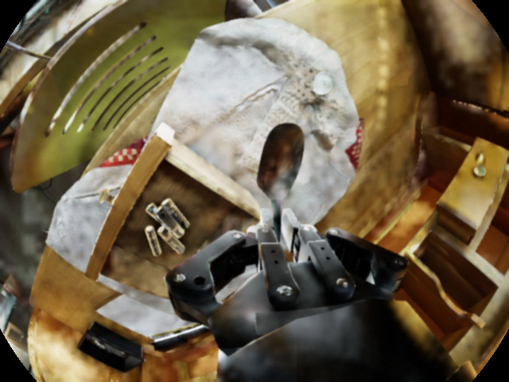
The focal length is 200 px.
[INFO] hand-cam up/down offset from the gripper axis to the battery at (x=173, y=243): 7 centimetres down
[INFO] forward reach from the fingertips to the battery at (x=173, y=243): 7 centimetres
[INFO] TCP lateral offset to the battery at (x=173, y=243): 13 centimetres to the left
